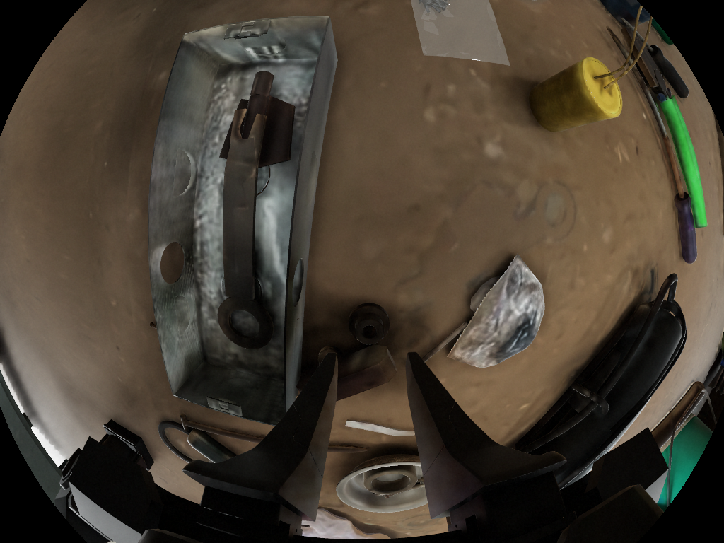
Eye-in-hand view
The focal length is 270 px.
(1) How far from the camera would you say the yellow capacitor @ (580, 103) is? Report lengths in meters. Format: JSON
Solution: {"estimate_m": 0.086}
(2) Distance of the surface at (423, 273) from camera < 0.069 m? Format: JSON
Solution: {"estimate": false}
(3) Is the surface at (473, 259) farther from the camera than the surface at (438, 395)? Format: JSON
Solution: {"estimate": true}
